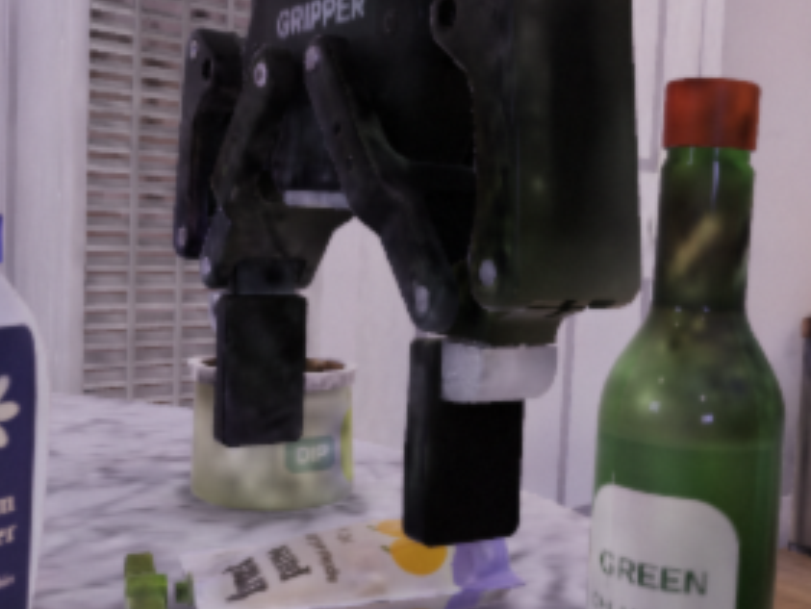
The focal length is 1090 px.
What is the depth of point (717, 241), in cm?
26.7
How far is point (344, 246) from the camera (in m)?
1.833
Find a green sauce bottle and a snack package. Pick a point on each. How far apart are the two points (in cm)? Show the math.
Green sauce bottle: at (720, 411), depth ≈ 25.9 cm
Snack package: at (330, 587), depth ≈ 35.0 cm
Offset in the image plane ≈ 12.7 cm
Depth offset = 35.0 − 25.9 = 9.1 cm
Total distance = √(offset in the image plane² + depth offset²) = √(12.7² + 9.1²) = 15.6 cm
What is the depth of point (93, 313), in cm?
138.1
